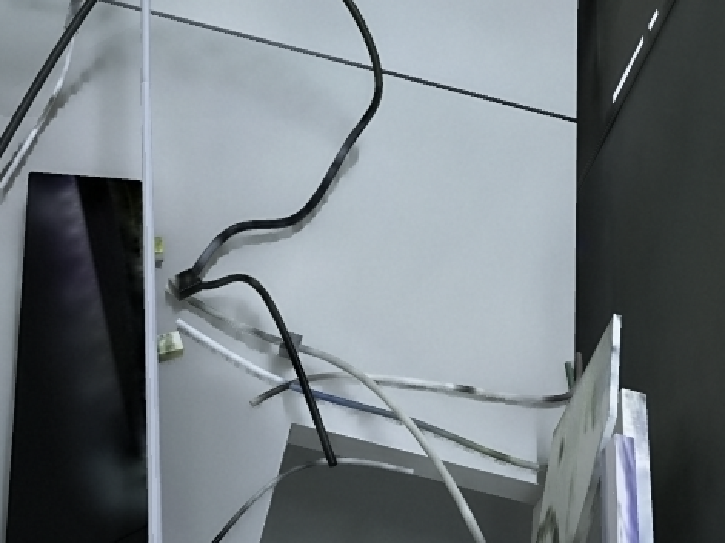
1. From this vantage point, how far off is the surface at 377,168?
684 mm
2. Check whether the distance from the camera to the surface at 374,203 exceeds 1000 mm. Return a boolean.
false
3. depth from camera for the surface at 171,219
612 mm
4. Estimate, in the real 3D scene, the distance from the surface at 377,168 to the surface at 374,203.
40 mm
5. Of the surface at 437,139 and the surface at 594,371, which lies nearer to the camera?
the surface at 594,371
6. What is the distance between the camera and the surface at 199,426?
512 mm
7. distance the surface at 171,219 and the surface at 199,426
166 mm
8. Where along the depth axis is the surface at 143,176, counting from the camera?
489 mm
